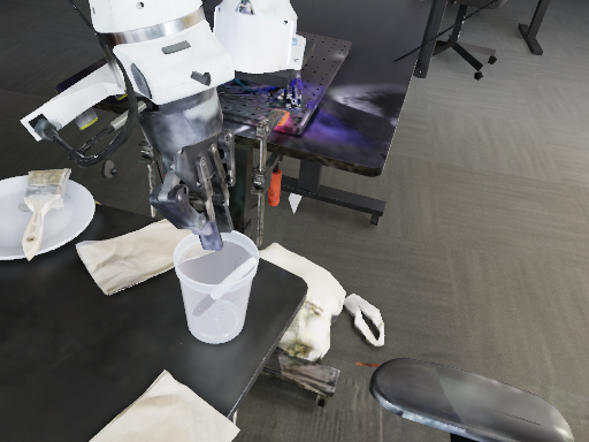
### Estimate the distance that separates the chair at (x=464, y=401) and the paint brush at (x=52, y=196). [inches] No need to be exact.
25 inches

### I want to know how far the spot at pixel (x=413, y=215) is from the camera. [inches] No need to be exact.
80 inches

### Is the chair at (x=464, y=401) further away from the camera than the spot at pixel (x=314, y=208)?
no

